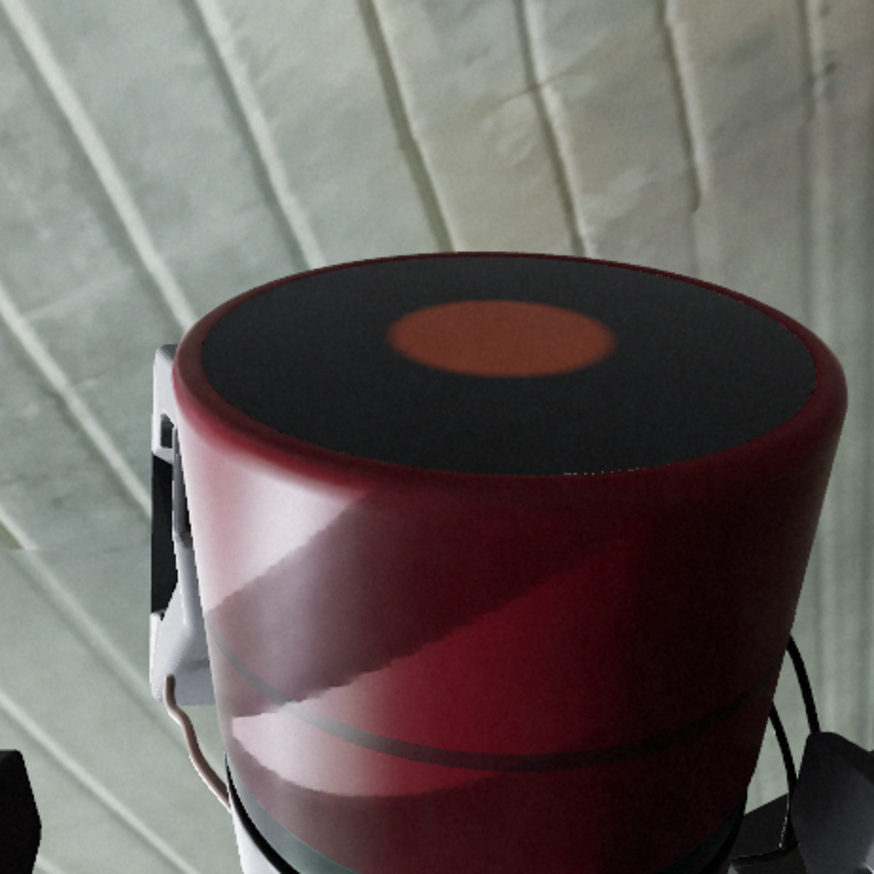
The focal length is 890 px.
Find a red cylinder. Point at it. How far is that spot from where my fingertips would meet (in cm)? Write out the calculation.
Where the fingertips would meet: pixel (415, 781), depth ≈ 10.9 cm
Red cylinder: pixel (536, 443), depth ≈ 6.9 cm
Forward = object depth - fingertip depth = 6.9 - 10.9 = -4.0 cm
Right of the fingertips ≈ 0.9 cm
Down from the fingertips ≈ -4.0 cm
Distance = √(forward² + right² + down²) = √((-4.0)² + 0.9² + (-4.0)²) = 5.7 cm
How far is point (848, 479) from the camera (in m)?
0.610
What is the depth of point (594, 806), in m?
0.078
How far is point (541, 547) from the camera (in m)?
0.064
